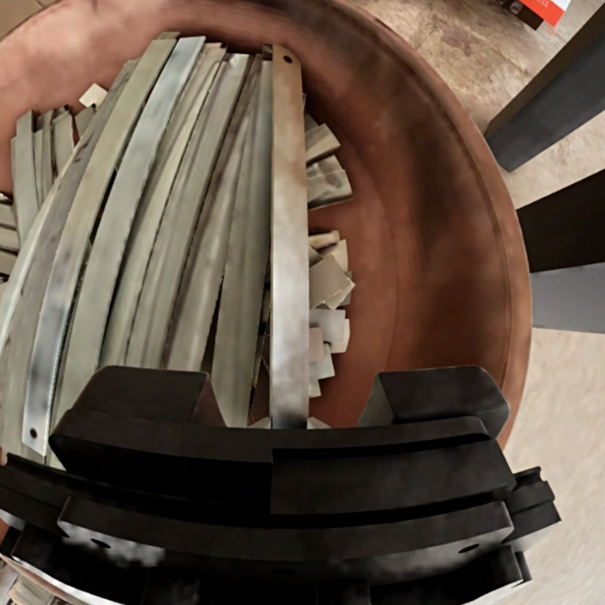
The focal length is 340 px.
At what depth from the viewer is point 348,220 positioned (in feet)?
0.690

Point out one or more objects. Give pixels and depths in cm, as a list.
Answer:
- metal strip [291, 283]: 15.8 cm

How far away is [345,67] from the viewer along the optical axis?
0.162 m

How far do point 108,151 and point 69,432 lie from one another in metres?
0.185

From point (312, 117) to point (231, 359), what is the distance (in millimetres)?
163

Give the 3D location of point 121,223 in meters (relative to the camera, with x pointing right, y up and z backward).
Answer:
(-0.094, 0.040, -0.155)

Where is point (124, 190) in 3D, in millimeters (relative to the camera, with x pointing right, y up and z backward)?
(-95, 59, -158)

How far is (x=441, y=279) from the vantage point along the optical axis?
0.160 meters

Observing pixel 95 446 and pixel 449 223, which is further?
pixel 449 223

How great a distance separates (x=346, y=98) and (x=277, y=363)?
15.6 centimetres

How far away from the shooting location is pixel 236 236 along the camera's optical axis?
16.7cm

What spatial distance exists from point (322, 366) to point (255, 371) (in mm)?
50

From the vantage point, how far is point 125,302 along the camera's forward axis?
0.158 meters

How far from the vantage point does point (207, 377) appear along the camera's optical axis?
49mm

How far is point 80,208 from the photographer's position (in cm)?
15.7

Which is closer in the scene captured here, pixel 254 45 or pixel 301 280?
pixel 301 280

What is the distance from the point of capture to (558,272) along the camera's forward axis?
0.997 feet
